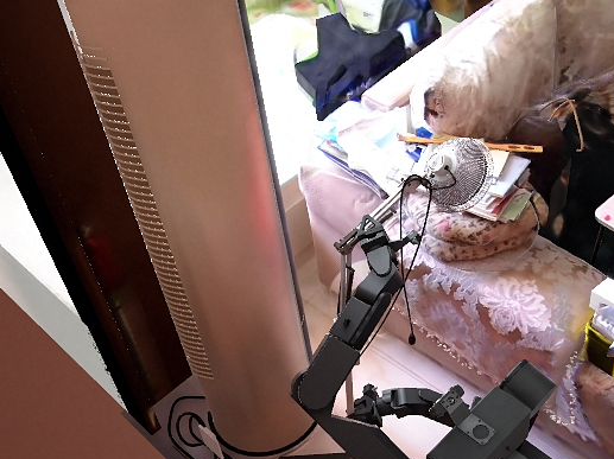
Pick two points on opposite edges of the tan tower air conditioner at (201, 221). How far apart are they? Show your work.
Actual size ≈ 36.3 cm
Endpoints: (141, 233), (283, 206)
Apparent size = √((283 − 141)² + (233 − 206)²) = 145 px
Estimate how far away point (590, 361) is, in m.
2.576
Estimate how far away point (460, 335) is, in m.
2.798
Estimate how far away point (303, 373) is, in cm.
201.5
